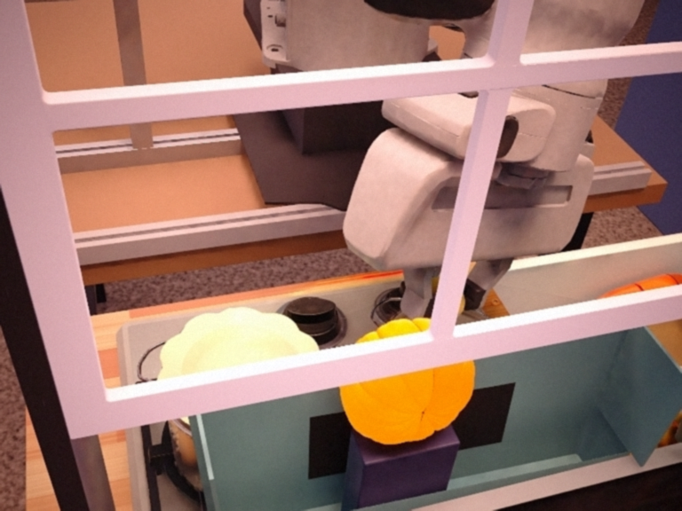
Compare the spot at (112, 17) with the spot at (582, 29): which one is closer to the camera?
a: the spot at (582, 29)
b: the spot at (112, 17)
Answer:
a
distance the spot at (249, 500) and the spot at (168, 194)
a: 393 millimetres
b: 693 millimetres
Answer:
a
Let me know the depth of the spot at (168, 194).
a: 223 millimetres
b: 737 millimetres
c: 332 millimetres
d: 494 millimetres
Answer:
b
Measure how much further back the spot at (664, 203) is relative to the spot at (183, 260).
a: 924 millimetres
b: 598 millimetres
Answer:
a
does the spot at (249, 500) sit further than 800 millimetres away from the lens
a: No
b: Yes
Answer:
a
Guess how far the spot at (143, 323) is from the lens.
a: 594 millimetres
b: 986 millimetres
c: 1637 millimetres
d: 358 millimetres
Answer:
a
